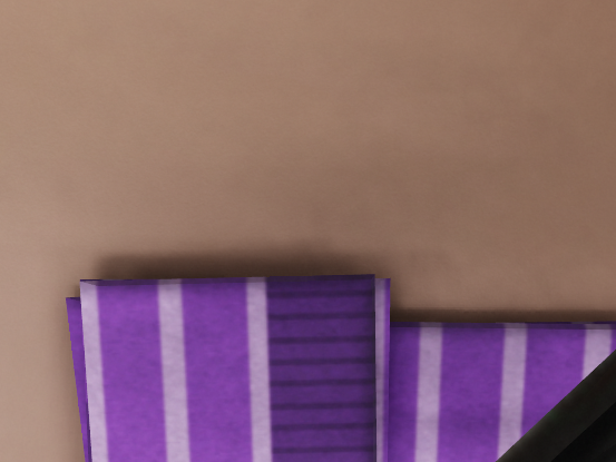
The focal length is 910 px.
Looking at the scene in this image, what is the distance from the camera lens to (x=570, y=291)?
289 mm

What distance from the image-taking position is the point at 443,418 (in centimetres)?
28.5

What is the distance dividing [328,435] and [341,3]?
5.15 inches

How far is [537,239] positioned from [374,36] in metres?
0.081

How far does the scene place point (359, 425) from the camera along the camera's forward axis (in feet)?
0.901

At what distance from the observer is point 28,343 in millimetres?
288

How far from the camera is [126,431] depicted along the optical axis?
0.900 ft

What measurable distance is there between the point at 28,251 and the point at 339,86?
110 millimetres

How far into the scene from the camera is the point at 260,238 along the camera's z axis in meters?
0.284

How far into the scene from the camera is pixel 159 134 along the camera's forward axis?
27.8cm

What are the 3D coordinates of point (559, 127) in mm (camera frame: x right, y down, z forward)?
(77, -32, 280)

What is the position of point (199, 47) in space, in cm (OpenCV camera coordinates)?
(-3.3, -5.5, 27.4)

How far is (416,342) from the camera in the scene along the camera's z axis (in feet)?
0.920

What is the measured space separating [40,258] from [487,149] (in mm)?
144

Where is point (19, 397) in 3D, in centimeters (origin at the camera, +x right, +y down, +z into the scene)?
(-9.3, 5.4, 29.1)

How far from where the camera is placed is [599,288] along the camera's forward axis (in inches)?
11.37
